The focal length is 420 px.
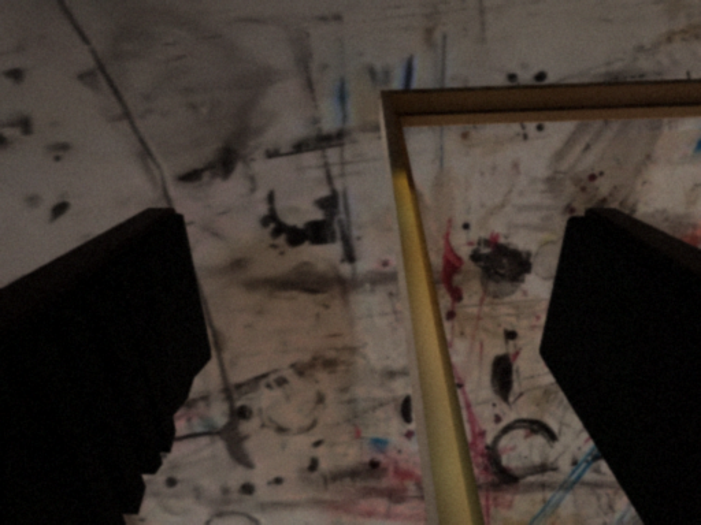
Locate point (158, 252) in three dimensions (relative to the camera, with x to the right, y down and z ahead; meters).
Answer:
(-0.025, -0.001, 0.055)

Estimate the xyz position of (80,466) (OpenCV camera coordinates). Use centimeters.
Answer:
(-2.5, 1.9, 3.9)

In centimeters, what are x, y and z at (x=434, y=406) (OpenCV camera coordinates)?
(2.0, 3.4, 10.0)

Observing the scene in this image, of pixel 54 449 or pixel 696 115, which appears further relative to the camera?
pixel 696 115

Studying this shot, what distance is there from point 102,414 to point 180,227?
2.8 centimetres

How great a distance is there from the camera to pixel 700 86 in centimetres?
24.0

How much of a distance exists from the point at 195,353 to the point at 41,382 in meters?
0.033

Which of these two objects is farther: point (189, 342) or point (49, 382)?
point (189, 342)

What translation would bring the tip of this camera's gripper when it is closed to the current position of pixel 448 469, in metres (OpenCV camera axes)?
(0.017, 0.040, 0.021)

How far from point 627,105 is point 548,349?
244 millimetres

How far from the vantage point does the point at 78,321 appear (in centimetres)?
3.8

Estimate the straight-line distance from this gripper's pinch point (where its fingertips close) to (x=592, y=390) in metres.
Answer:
0.033

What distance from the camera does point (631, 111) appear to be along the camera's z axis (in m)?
0.245

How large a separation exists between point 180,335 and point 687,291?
0.062 metres

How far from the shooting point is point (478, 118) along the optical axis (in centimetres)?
24.7

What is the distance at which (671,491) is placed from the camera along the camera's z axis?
4.1 centimetres

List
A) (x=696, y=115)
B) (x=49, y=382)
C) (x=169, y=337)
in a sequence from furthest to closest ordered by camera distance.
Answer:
(x=696, y=115) > (x=169, y=337) > (x=49, y=382)

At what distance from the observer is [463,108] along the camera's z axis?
9.80 inches

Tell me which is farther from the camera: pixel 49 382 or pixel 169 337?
pixel 169 337

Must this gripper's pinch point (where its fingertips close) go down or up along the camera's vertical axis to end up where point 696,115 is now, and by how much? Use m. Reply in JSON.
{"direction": "up", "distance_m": 0.091}

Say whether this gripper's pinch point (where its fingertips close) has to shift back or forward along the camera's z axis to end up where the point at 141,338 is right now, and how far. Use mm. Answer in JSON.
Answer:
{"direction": "back", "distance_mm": 21}

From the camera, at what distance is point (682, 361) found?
0.040 m

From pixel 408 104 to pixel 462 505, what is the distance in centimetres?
21.6

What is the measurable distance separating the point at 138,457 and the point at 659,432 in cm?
5.7

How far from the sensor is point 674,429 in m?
0.041

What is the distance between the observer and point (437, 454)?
9.2 cm

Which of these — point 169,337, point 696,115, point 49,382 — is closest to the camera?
point 49,382
